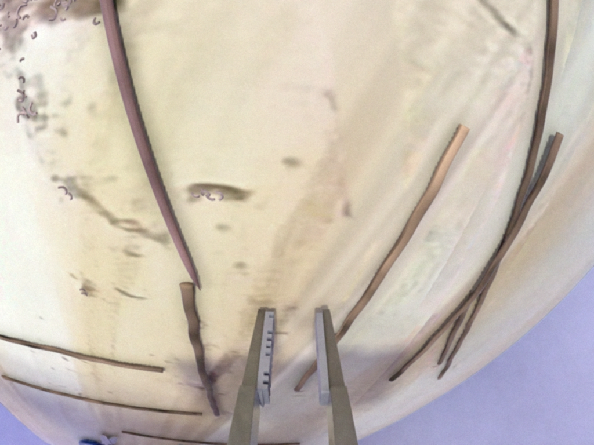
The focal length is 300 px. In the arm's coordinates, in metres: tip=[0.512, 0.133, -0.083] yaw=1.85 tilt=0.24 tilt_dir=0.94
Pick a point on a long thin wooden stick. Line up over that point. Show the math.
Long thin wooden stick: pixel (188, 413)
Where the gripper would land: (291, 305)
Error right in the picture ≈ -0.096 m
Error up in the picture ≈ -0.154 m
Picture right, in the arm's axes = (cos(yaw), sin(yaw)) = (cos(1.85), sin(1.85)) = (-0.276, 0.961)
Picture up, in the arm's axes = (-sin(yaw), cos(yaw)) = (-0.961, -0.276)
Move = error right × picture right + error up × picture up = -0.096 × (-0.276, 0.961) + (-0.154) × (-0.961, -0.276) = (0.174, -0.050) m
Goal = tip + move = (0.512, 0.133) + (0.174, -0.050) = (0.686, 0.083) m
Distance to move = √(0.174² + (-0.050)²) = 0.181 m
Already lined up (within 0.02 m)? 0.181 ≥ 0.02, so no
